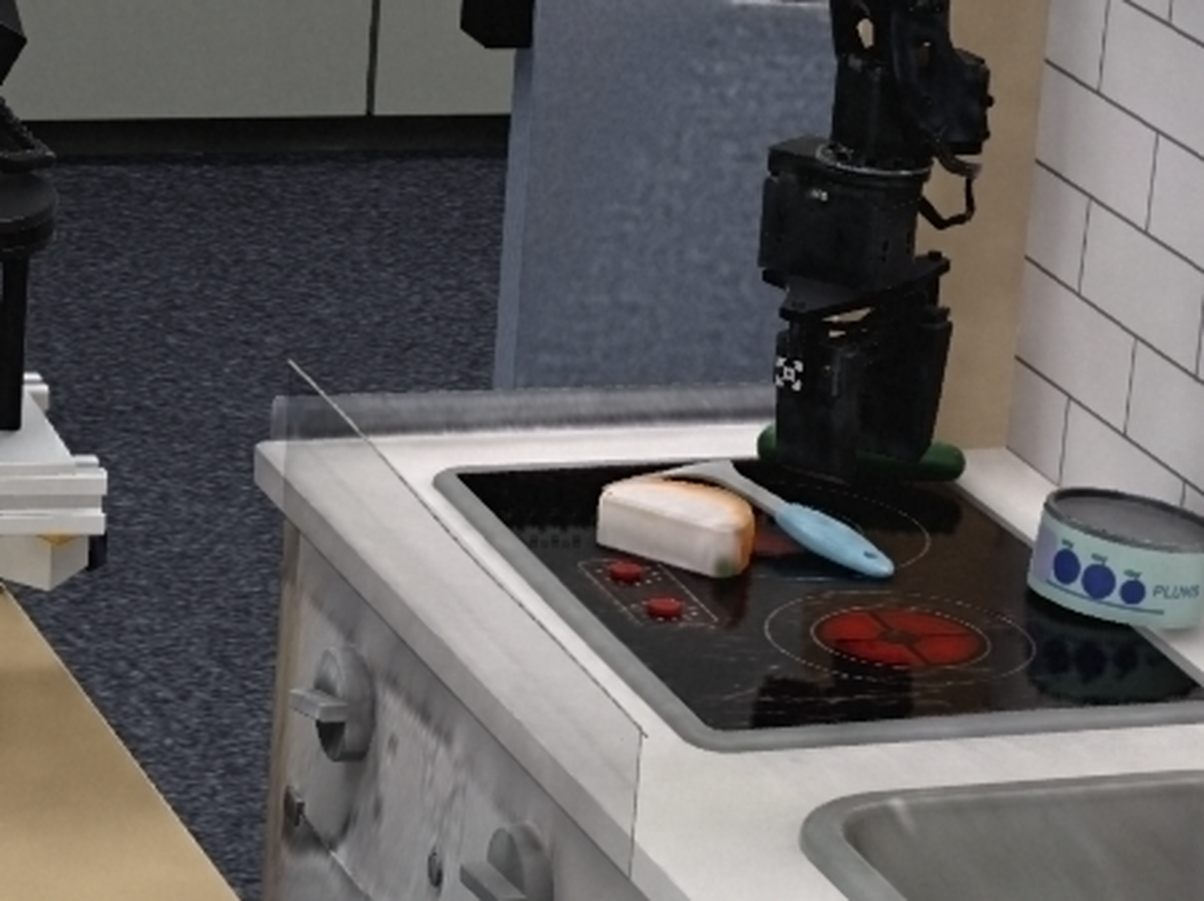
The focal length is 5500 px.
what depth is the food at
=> 1.90m
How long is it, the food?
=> 0.06m
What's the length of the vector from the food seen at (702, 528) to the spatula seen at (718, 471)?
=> 0.07m
